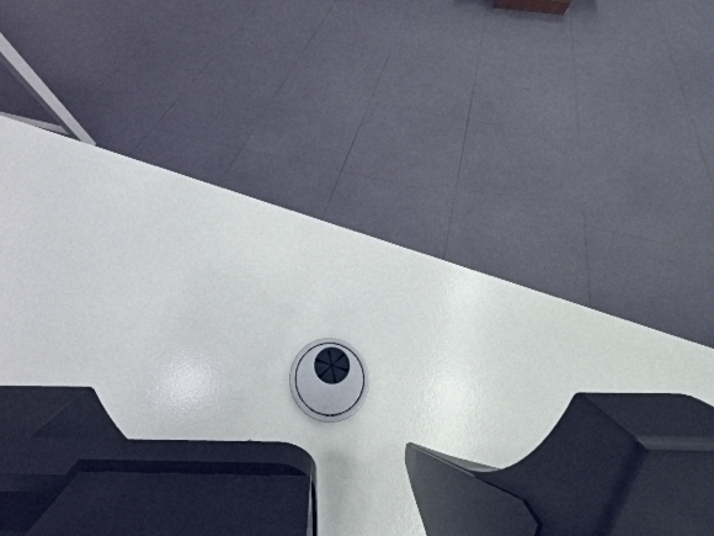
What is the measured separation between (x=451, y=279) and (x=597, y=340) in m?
0.115

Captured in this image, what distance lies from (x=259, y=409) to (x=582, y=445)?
199 mm

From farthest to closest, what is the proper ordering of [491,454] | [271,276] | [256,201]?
[256,201] > [271,276] > [491,454]

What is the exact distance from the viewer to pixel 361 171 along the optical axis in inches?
52.19

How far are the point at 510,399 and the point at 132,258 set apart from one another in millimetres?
335

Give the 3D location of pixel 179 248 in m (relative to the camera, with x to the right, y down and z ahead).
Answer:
(-0.172, -0.019, 0.253)

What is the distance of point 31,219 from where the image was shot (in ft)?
0.824

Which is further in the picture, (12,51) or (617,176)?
(617,176)

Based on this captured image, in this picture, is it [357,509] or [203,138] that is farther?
[203,138]

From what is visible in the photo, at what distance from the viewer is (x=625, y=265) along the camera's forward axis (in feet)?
3.981

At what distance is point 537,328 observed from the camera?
0.830 ft

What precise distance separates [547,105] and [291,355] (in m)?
1.927

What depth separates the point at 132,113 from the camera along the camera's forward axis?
1391 millimetres

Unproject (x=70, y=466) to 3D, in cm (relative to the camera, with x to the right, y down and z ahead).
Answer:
(-3.5, 2.4, 3.0)

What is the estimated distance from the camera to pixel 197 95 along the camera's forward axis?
1.491 meters

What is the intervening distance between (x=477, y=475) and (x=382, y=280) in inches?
7.16

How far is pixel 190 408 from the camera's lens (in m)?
0.196

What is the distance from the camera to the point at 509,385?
0.230 meters

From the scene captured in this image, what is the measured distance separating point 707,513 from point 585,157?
1782mm

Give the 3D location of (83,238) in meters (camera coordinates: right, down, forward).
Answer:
(-0.270, -0.029, 0.248)

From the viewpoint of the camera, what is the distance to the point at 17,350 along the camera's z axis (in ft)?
0.649

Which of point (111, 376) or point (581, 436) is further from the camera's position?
point (111, 376)

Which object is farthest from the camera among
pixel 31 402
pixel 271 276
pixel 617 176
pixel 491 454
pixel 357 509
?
pixel 617 176
